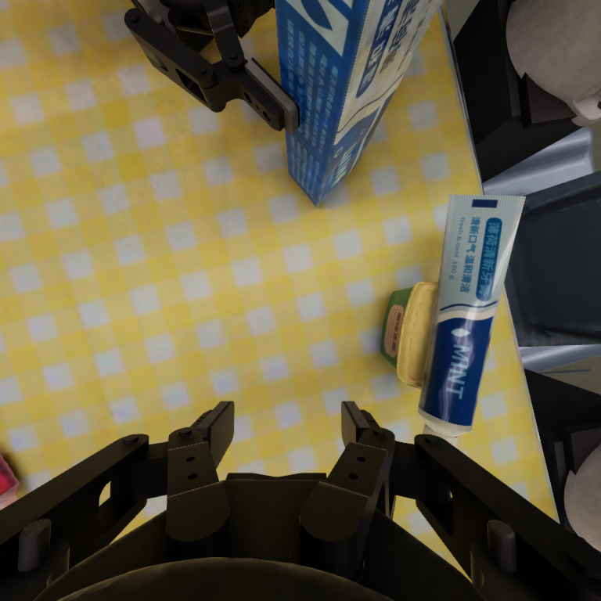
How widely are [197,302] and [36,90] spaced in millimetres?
261

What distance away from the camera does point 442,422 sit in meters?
0.175

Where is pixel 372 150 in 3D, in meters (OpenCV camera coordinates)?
(0.074, -0.155, 0.261)

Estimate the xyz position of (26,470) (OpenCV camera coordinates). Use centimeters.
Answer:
(-29.1, 18.1, 26.7)

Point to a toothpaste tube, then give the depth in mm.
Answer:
[446, 386], 177 mm

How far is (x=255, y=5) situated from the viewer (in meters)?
0.155

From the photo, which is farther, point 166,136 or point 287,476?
point 166,136

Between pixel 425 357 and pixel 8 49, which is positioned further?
pixel 8 49

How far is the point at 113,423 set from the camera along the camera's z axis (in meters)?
0.268

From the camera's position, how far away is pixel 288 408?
272mm

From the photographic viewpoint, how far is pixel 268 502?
0.066 m

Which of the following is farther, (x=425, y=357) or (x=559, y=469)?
(x=559, y=469)

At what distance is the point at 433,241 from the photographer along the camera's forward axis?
0.877 feet

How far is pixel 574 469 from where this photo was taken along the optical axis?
276 millimetres

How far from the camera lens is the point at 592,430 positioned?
0.899 feet

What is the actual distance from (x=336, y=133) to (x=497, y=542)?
0.560ft

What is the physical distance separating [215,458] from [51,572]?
0.063m

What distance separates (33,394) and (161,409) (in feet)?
0.437
